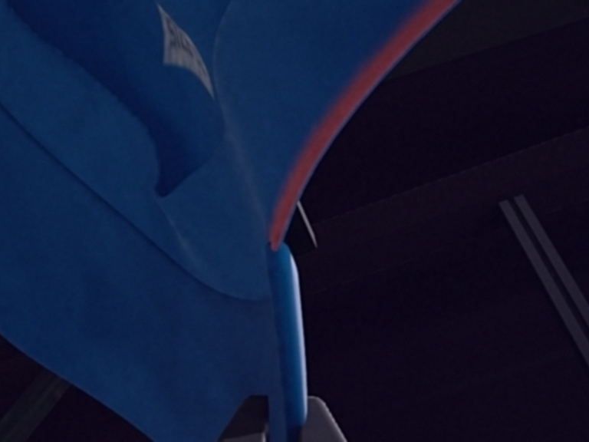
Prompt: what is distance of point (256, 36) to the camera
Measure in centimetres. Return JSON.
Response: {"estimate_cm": 8.4}

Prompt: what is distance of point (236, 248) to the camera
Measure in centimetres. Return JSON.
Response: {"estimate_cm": 13.3}

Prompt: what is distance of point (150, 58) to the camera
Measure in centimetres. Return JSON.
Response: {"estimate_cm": 18.1}

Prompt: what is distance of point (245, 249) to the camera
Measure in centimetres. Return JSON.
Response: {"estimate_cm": 12.9}

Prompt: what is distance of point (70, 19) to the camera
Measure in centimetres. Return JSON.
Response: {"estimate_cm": 19.2}

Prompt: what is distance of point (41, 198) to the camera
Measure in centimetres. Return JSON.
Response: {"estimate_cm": 19.7}

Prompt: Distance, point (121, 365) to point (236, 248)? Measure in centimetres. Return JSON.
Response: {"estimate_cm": 9.1}

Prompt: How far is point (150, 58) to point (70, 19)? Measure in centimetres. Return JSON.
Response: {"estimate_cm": 2.8}

